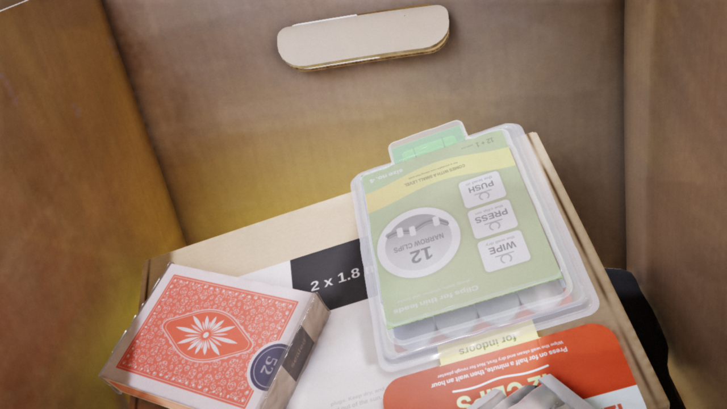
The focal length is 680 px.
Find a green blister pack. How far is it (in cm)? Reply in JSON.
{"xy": [483, 254], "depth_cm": 29.5}
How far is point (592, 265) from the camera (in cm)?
29.9
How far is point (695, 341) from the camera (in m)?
0.344
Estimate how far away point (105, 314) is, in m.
0.370
